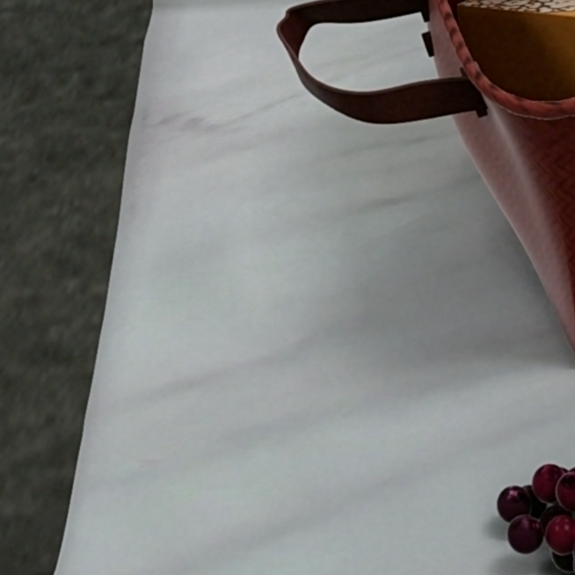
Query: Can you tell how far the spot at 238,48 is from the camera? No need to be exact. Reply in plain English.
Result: Approximately 5ft.
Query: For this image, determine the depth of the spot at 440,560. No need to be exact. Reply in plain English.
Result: 4ft, roughly.
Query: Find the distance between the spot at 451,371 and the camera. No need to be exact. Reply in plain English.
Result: The camera is 5ft from the spot at 451,371.
